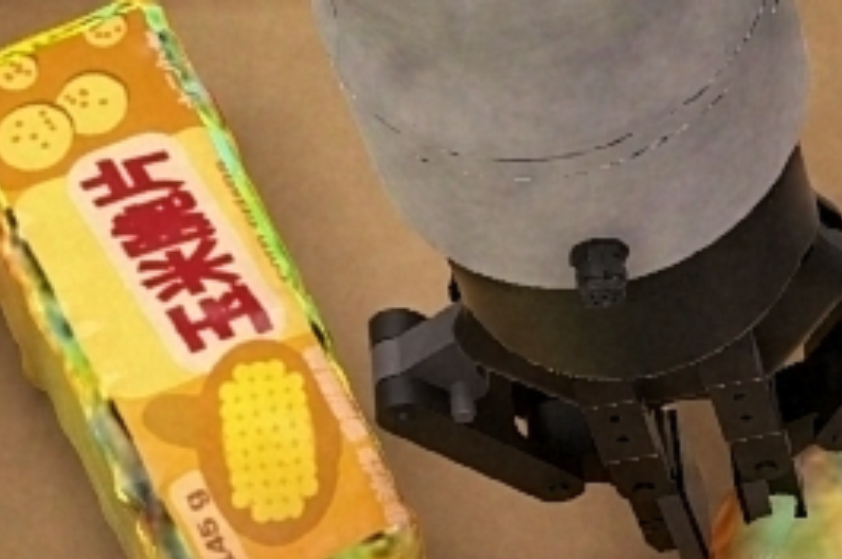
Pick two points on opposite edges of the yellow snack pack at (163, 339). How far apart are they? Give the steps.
Real size ~ 6.8 cm
Edge pixels: (47, 396), (298, 273)
Size in the image = sqrt((298 - 47)**2 + (396 - 273)**2) = 280 px
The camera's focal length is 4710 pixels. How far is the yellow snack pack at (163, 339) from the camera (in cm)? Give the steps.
Depth = focal length * real size / size in the image = 4710 * 6.8 / 280 = 114.4 cm
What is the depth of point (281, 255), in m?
1.086
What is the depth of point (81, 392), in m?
1.071
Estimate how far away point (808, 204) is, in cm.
95.2
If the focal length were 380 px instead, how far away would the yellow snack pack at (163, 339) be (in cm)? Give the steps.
Depth = focal length * real size / size in the image = 380 * 6.8 / 280 = 9.2 cm
